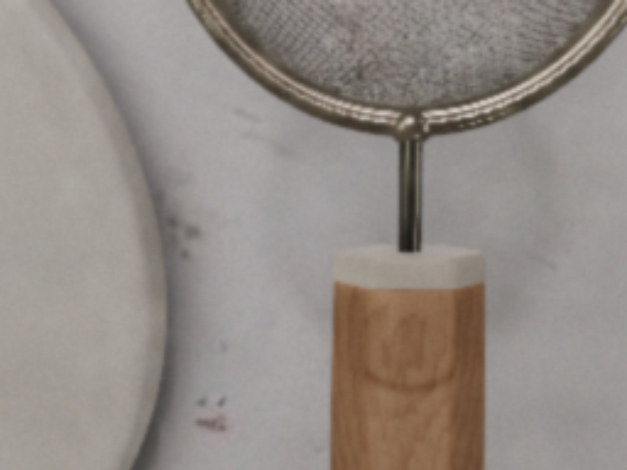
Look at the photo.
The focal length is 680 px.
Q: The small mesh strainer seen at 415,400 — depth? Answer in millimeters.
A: ~89 mm
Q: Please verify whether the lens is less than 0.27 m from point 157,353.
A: Yes
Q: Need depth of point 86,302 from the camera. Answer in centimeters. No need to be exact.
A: ~16 cm
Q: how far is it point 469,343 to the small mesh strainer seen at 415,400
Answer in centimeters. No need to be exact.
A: ~1 cm
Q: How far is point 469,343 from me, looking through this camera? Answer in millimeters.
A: ~90 mm
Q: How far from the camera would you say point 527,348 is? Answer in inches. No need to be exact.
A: ~7 in
